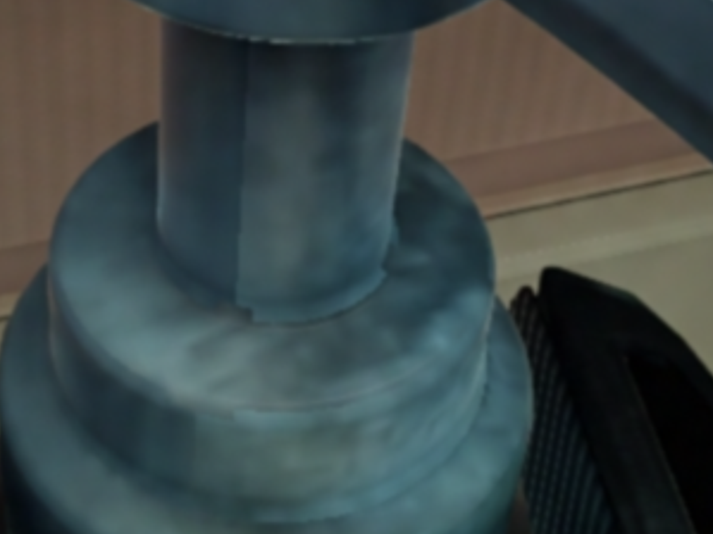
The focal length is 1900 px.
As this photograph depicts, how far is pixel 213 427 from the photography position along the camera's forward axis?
90 millimetres

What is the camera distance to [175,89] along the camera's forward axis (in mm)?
85

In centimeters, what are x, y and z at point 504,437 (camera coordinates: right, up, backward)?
(0.8, -0.9, -10.1)

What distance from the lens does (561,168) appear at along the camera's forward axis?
0.263m

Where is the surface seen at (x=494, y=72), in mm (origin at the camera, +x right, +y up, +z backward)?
(17, 25, -246)

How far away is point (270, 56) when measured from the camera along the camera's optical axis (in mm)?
80

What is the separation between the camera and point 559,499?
109mm

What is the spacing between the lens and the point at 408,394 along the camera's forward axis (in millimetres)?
91

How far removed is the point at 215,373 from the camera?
90mm

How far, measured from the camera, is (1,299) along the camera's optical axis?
23.8cm

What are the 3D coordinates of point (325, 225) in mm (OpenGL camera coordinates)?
(-1, 2, -88)

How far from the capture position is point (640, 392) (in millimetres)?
113
